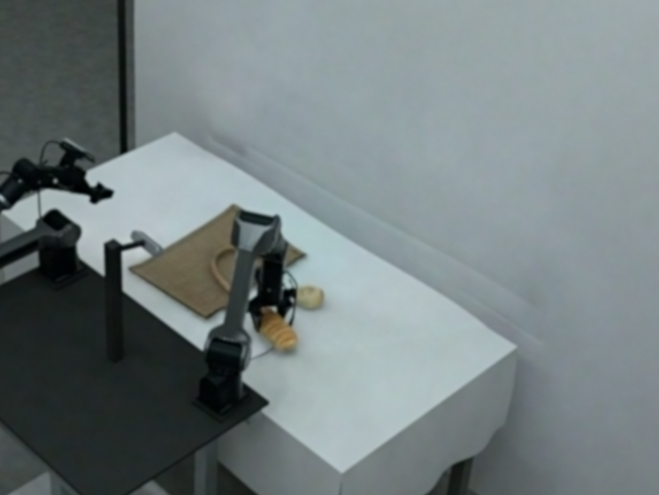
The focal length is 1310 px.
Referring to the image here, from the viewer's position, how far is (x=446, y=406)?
3.142 m

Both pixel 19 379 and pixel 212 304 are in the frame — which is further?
pixel 212 304

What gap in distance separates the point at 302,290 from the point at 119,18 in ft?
4.249

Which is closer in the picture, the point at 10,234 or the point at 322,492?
the point at 322,492

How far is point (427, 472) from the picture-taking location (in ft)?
10.442

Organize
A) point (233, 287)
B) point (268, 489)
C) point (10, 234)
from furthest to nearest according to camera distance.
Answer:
1. point (10, 234)
2. point (268, 489)
3. point (233, 287)

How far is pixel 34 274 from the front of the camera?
10.595ft

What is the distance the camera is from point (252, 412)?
291.5 cm

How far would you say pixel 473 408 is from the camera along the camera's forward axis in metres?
3.231

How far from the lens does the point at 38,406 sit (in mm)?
2874

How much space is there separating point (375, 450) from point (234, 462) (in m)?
0.410

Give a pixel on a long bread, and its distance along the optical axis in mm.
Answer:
(279, 329), 3188 mm

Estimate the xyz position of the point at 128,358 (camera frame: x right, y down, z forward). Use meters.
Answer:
(-0.464, 0.256, 3.021)

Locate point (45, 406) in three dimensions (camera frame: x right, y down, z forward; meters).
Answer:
(-0.626, 0.349, 2.875)

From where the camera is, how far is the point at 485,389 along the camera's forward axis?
3244 millimetres

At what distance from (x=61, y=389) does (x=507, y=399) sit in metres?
1.146

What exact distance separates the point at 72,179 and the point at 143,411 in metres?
0.594

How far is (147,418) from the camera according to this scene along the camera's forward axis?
9.420 ft
